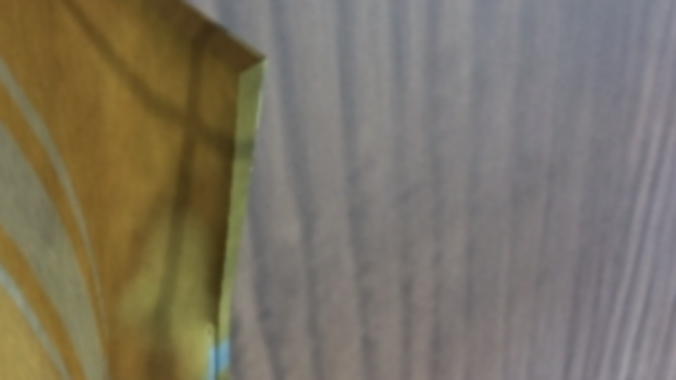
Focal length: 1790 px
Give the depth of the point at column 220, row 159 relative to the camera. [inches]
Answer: 6 in
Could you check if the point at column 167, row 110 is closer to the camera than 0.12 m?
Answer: No
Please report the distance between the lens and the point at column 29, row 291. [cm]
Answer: 22 cm
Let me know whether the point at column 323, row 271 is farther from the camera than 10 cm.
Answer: Yes
